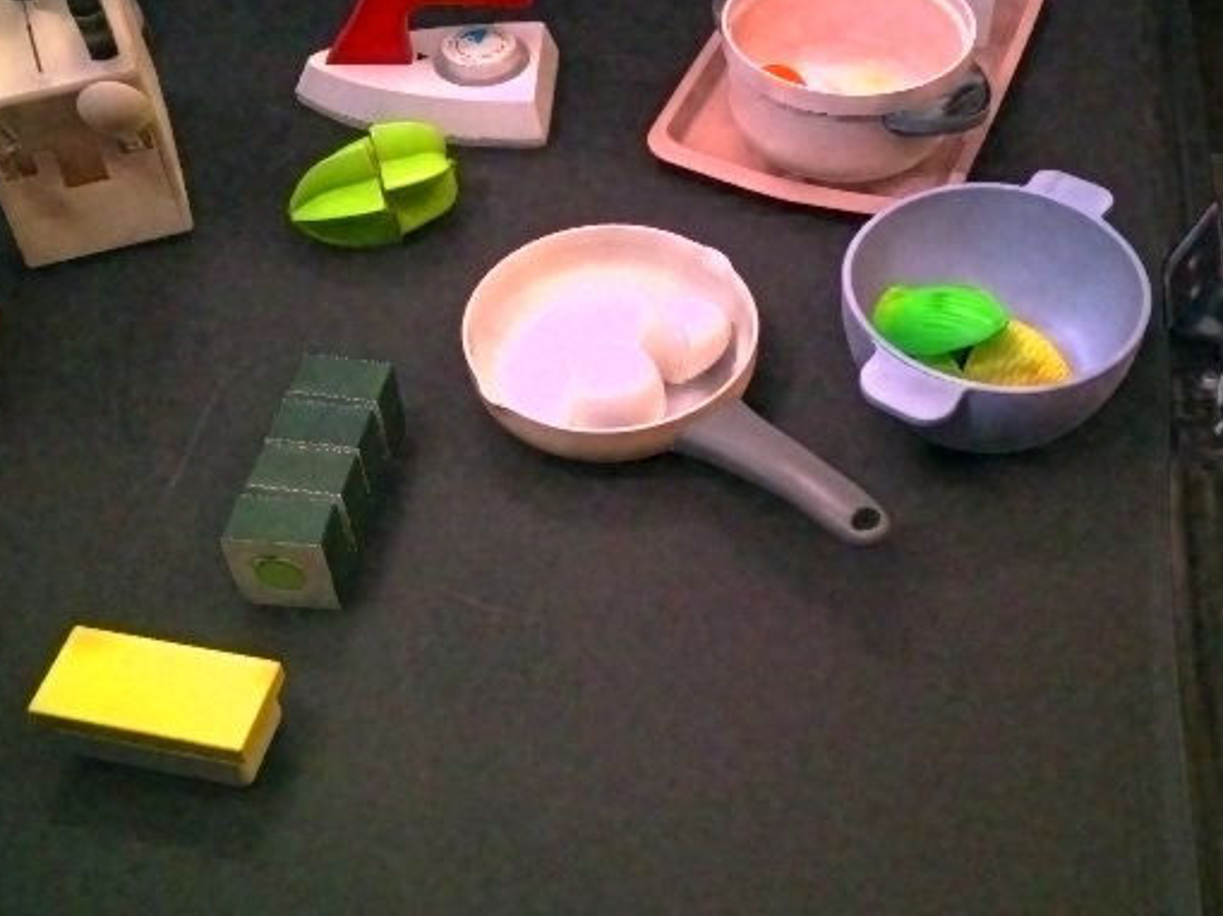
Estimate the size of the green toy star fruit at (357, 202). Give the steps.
Physical span ≈ 7.3 cm
Edges: (310, 234), (445, 144)
Span in pixels = √((445 − 310)² + (234 − 144)²) = 162 px
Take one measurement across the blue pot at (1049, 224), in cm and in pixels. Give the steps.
Physical span ≈ 11.9 cm
Edges: (846, 338), (1150, 292)
Span in pixels = √((1150 − 846)² + (338 − 292)²) = 307 px
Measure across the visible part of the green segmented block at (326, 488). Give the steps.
Physical span ≈ 5.0 cm
Edges: (261, 450), (373, 517)
Span in pixels = √((373 − 261)² + (517 − 450)²) = 131 px
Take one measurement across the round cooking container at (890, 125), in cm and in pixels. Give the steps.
Physical span ≈ 11.5 cm
Edges: (729, 89), (975, 40)
Span in pixels = √((975 − 729)² + (89 − 40)²) = 251 px
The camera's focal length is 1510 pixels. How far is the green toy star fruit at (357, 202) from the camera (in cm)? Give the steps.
Depth = focal length × physical span ÷ span in pixels = 1510 × 7.3 ÷ 162 = 68.0 cm
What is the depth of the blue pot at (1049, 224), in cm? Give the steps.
Depth = focal length × physical span ÷ span in pixels = 1510 × 11.9 ÷ 307 = 58.5 cm
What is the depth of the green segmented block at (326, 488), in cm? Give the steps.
Depth = focal length × physical span ÷ span in pixels = 1510 × 5.0 ÷ 131 = 57.6 cm
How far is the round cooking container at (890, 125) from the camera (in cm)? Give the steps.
Depth = focal length × physical span ÷ span in pixels = 1510 × 11.5 ÷ 251 = 69.2 cm
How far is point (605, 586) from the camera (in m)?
0.553
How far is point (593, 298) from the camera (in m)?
0.649
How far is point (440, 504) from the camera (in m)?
0.580
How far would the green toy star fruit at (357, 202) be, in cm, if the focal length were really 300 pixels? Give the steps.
Depth = focal length × physical span ÷ span in pixels = 300 × 7.3 ÷ 162 = 13.5 cm
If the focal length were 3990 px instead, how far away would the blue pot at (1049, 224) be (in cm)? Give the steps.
Depth = focal length × physical span ÷ span in pixels = 3990 × 11.9 ÷ 307 = 154.7 cm
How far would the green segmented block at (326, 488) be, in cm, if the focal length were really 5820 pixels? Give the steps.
Depth = focal length × physical span ÷ span in pixels = 5820 × 5.0 ÷ 131 = 222.1 cm
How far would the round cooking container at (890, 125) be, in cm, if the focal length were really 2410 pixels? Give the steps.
Depth = focal length × physical span ÷ span in pixels = 2410 × 11.5 ÷ 251 = 110.4 cm
